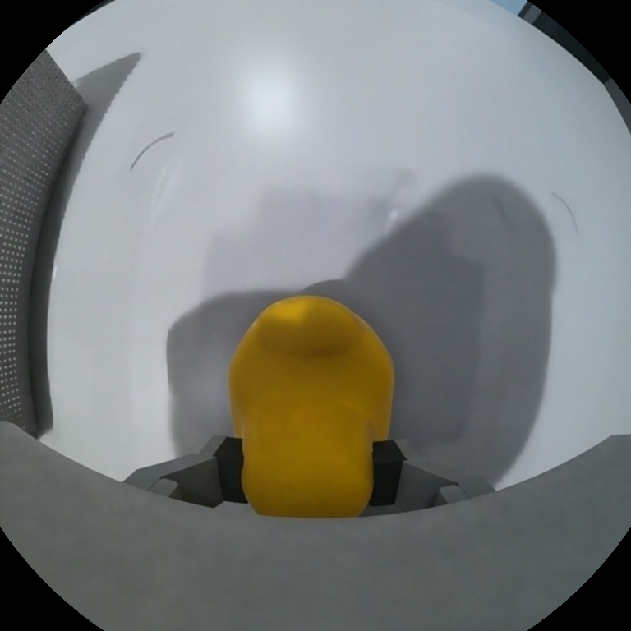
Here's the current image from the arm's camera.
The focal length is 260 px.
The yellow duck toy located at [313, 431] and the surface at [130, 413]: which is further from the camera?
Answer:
surface at [130, 413]
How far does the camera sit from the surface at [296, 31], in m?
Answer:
0.122
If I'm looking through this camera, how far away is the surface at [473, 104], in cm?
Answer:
12.5
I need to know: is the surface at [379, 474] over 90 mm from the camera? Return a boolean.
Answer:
False
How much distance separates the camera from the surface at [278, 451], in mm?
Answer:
61
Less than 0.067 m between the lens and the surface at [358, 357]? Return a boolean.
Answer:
False
